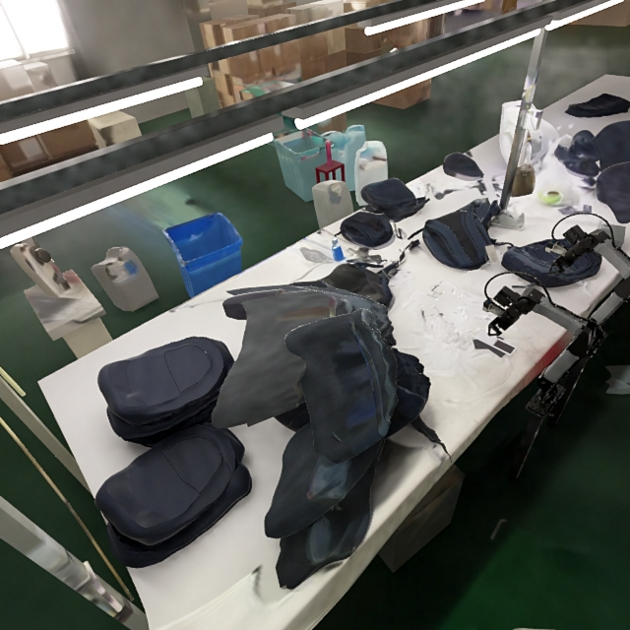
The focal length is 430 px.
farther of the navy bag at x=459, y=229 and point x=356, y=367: the navy bag at x=459, y=229
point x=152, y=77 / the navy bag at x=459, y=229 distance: 2.0 m
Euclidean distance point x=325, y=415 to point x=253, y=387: 0.3 m
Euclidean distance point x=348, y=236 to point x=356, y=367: 1.5 m
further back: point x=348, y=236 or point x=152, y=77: point x=348, y=236
